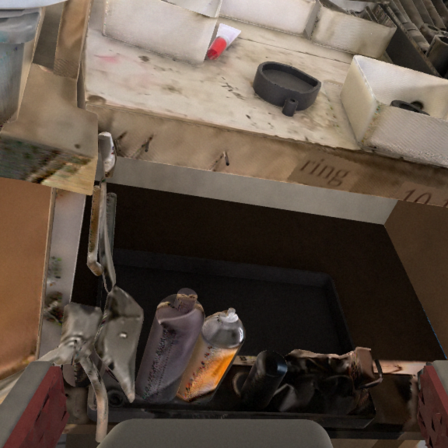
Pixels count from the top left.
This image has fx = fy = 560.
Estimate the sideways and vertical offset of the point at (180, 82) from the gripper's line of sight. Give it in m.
Left by 0.058 m / up by 0.035 m.
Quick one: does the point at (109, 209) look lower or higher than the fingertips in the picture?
Higher.
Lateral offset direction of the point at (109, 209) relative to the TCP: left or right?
Left.
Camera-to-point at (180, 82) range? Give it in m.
0.436 m.
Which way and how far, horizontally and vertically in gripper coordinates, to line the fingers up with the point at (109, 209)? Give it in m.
Left by 0.112 m / down by 0.055 m.
